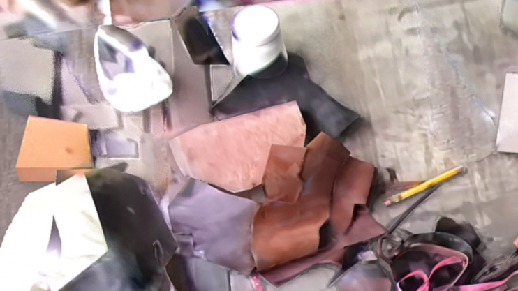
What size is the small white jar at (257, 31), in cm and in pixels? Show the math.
Actual size ≈ 10.8 cm
Edges: (256, 5), (261, 78)
Size in the image = √((261 − 256)² + (78 − 5)²) = 73 px
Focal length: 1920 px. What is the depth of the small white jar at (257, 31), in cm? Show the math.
Distance = focal length × actual size ÷ size in the image = 1920 × 10.8 ÷ 73 = 284.1 cm
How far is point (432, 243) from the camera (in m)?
2.60
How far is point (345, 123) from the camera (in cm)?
276.5
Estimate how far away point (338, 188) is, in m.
2.68
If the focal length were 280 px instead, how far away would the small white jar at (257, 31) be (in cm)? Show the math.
Distance = focal length × actual size ÷ size in the image = 280 × 10.8 ÷ 73 = 41.4 cm
